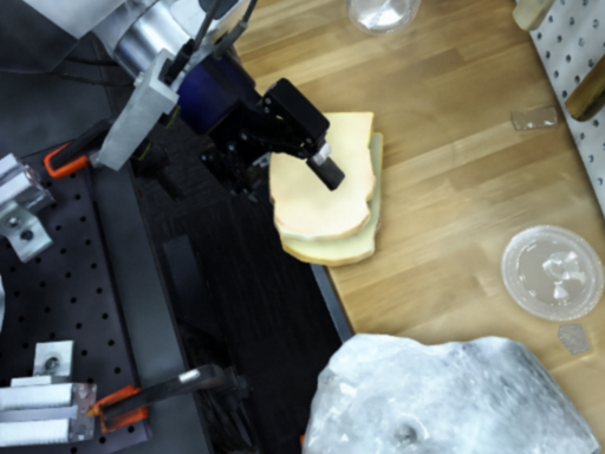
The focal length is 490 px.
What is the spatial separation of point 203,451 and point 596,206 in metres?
0.44

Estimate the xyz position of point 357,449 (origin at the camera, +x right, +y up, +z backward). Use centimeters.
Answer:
(4.5, -18.6, -41.3)

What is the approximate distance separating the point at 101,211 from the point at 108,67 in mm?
1157

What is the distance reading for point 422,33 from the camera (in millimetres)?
582

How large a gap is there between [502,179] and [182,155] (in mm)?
1021

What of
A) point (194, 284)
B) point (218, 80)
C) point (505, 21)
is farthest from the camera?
point (194, 284)

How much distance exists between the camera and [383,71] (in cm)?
56.7

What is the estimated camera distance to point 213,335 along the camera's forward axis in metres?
1.13

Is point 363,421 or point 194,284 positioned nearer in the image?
point 363,421

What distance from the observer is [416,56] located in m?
0.57

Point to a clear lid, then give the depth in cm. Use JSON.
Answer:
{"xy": [534, 266], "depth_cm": 47.1}

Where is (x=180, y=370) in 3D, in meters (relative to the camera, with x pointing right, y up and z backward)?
(-0.110, -0.129, -0.436)

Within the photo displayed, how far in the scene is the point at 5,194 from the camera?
17.21 inches

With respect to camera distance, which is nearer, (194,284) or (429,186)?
(429,186)

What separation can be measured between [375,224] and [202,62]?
22.0 cm

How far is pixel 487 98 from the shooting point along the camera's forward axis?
1.809ft

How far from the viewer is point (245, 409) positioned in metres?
1.07

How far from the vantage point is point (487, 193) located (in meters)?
0.52
